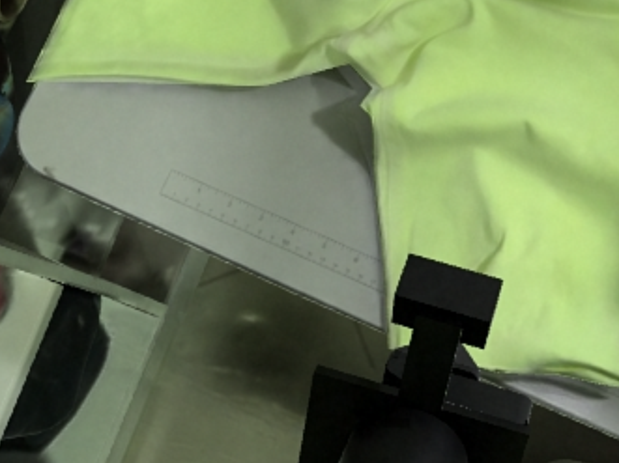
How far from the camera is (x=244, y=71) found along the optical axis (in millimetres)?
850

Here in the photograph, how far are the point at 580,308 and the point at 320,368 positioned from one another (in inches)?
12.07

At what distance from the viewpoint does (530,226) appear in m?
0.800

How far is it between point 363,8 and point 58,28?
0.236m

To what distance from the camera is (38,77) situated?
0.886m

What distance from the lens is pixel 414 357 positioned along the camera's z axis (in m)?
0.494

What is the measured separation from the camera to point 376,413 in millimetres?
530

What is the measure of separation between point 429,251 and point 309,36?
177 mm

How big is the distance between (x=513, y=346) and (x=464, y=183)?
0.121 m

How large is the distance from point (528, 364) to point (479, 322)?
310mm

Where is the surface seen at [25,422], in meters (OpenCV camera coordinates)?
(-0.319, 0.216, 1.337)

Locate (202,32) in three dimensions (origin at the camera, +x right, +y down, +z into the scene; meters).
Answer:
(-0.078, -0.147, 0.865)

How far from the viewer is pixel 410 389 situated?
1.650ft

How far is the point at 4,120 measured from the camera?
0.949m

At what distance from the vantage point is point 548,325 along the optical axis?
2.560 ft

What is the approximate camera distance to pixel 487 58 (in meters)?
0.818

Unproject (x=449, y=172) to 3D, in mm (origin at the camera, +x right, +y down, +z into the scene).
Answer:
(99, -42, 817)

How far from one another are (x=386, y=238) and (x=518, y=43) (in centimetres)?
16.8
